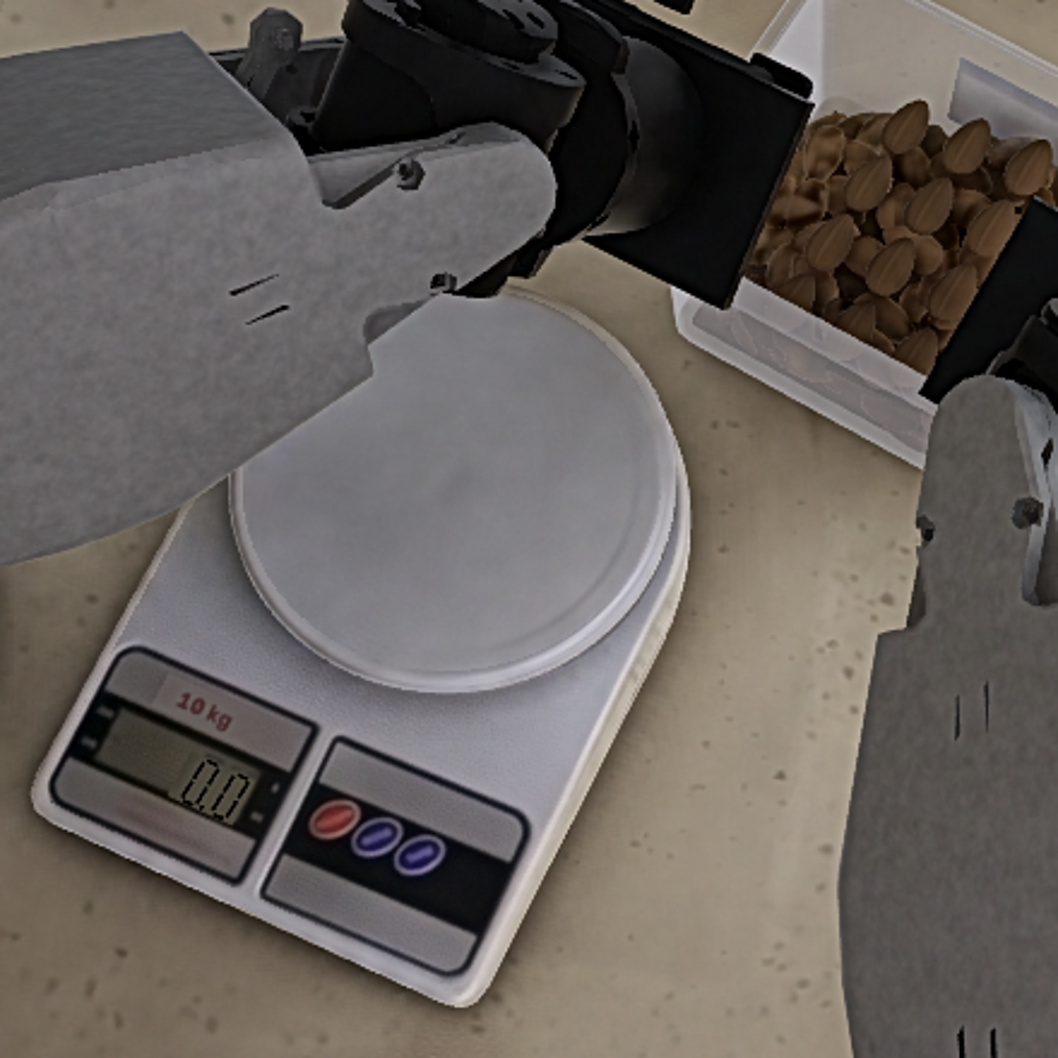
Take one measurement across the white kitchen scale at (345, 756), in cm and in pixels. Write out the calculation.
True span ≈ 21.8 cm
Opposite edges: (245, 913), (556, 300)
Apparent span = √((556 - 245)² + (913 - 300)²) = 687 px
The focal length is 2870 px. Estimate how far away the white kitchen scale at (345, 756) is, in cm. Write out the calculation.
Distance = focal length × true span / apparent span = 2870 × 21.8 / 687 = 91.1 cm
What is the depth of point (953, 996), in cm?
62.7
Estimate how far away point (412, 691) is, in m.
0.90
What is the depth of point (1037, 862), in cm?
61.8
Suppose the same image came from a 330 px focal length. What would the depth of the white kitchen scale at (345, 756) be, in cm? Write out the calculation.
Distance = focal length × true span / apparent span = 330 × 21.8 / 687 = 10.5 cm
